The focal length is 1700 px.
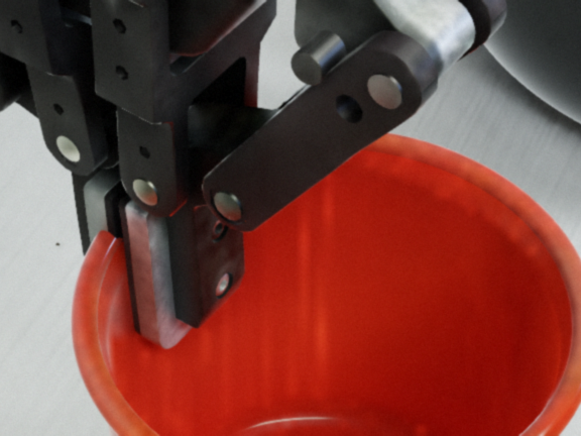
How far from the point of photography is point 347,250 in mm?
340

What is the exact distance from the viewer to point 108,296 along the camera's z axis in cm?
29.9

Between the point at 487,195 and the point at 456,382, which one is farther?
the point at 456,382

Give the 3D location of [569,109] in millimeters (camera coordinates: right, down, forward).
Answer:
(98, -38, 597)

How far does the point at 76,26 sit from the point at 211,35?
0.099ft

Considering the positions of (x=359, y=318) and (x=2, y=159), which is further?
(x=2, y=159)

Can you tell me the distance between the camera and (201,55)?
0.881ft

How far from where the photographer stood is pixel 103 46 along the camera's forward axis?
261 millimetres

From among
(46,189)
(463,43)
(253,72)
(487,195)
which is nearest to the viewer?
(463,43)

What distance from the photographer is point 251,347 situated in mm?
356

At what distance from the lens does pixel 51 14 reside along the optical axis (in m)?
0.27

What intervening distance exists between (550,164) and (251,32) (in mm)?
335

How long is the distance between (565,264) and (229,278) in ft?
0.20

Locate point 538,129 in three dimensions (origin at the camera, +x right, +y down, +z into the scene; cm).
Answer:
(8.9, -3.2, 61.2)

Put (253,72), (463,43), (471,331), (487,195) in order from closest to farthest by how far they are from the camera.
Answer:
(463,43) < (253,72) < (487,195) < (471,331)

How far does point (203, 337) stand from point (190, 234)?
54 mm

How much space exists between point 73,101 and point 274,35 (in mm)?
368

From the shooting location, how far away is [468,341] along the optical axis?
0.34 metres

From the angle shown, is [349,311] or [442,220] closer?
[442,220]

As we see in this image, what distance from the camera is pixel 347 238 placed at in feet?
1.11

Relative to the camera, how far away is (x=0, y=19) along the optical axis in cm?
27.3

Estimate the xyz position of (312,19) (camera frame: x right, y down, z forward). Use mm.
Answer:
(3, -29, 244)

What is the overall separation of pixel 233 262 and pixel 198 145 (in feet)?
0.12
